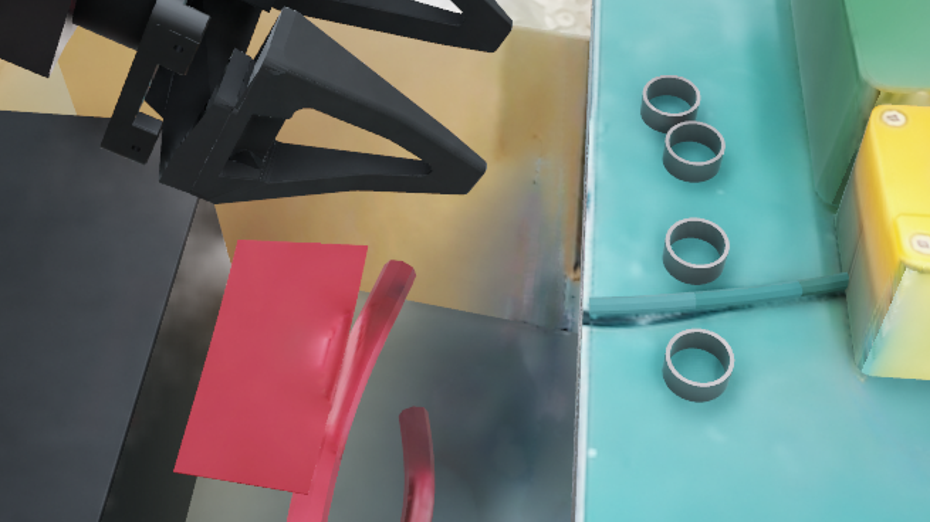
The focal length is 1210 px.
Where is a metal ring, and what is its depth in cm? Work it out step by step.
Location: (662, 84)
Endpoints: (640, 104), (699, 104)
Apparent size = 699 - 640 = 59 px
Real size: about 2.2 cm
Depth = focal length * real size / apparent size = 1210 * 2.2 / 59 = 45.1 cm
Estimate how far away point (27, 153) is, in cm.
111.1
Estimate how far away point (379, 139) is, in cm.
112.4
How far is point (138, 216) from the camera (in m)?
1.066
